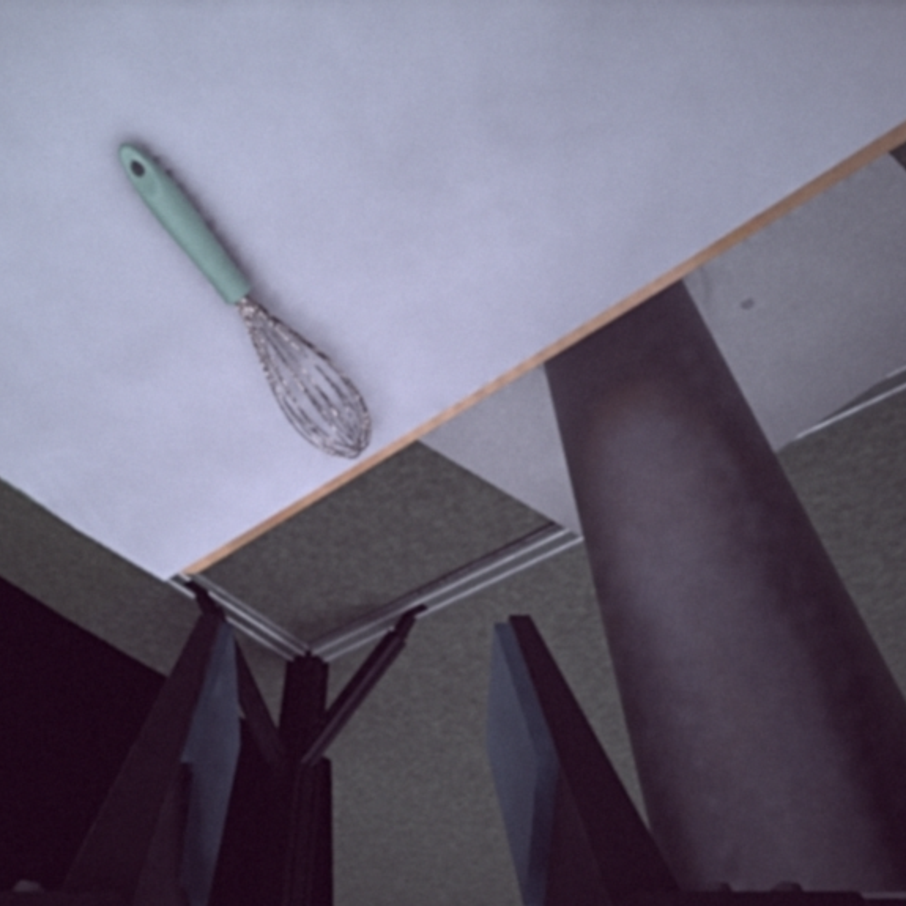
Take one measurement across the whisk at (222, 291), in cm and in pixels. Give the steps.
Real size ≈ 25.6 cm
Edges: (141, 200), (363, 450)
Size in the image = √((363 − 141)² + (450 − 200)²) = 334 px
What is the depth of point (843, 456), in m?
1.496
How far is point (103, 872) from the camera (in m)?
0.093
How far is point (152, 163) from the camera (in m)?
0.520
